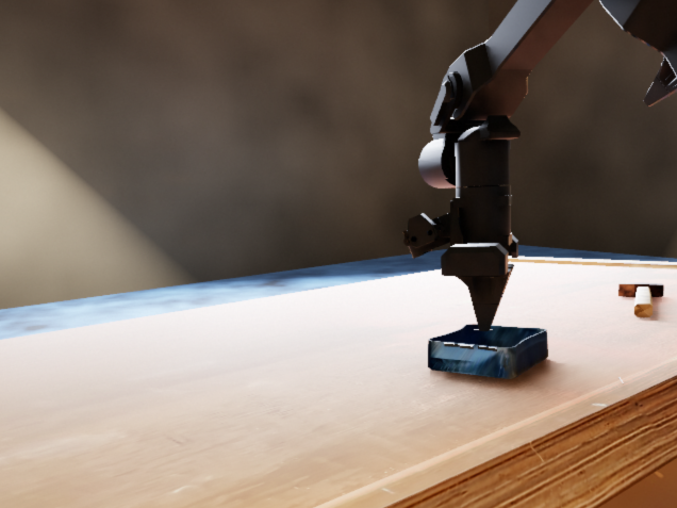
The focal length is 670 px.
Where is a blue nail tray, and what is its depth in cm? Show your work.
Location: (445, 355)
Opposite edges: (428, 347), (547, 355)
Apparent size = √((547 − 428)² + (355 − 347)²) = 119 px
True size ≈ 13.9 cm
Distance = focal length × true size / apparent size = 670 × 13.9 / 119 = 78.3 cm
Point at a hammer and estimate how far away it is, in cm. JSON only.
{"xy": [634, 290], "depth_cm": 114.2}
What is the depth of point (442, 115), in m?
0.696
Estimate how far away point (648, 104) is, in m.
0.832
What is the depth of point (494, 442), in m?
0.515
